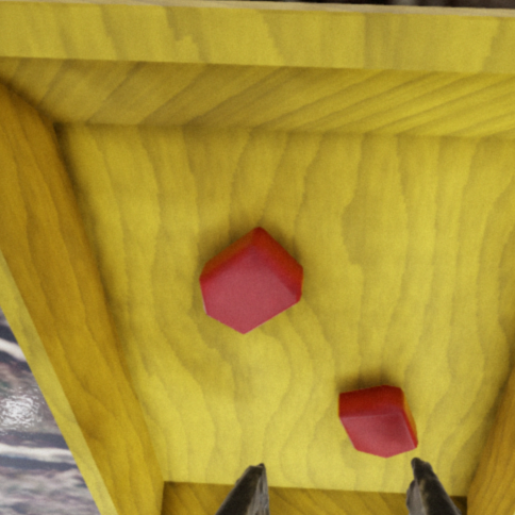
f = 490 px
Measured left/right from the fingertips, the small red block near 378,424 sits 0.3 inches to the right.
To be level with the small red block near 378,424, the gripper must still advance 0.3 inches.
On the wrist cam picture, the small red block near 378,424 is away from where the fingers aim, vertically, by 0.4 inches up.
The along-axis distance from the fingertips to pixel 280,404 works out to 0.6 inches.
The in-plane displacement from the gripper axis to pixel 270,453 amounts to 0.7 inches to the left and 0.5 inches down.
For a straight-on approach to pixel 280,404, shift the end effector 0.5 inches to the left and 0.3 inches up.
